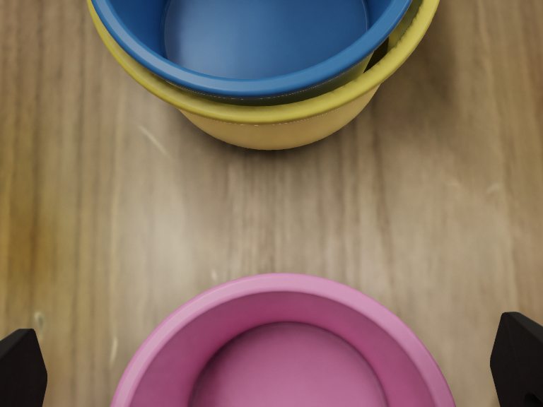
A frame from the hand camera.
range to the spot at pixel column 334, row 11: 182 mm
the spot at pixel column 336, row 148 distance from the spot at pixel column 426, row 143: 28 mm
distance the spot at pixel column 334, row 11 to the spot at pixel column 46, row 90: 96 mm
